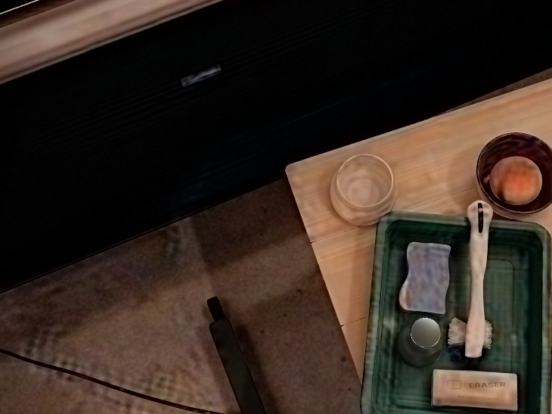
range the white brush @ (x=473, y=339) to the white cup @ (x=362, y=176): 0.34 meters.
true width of the orange peach @ (x=511, y=185): 0.08 meters.
the blue grey sponge @ (x=427, y=273) aperture needed: 0.07 meters.
the orange peach @ (x=511, y=185) depth from viewpoint: 1.41 meters.
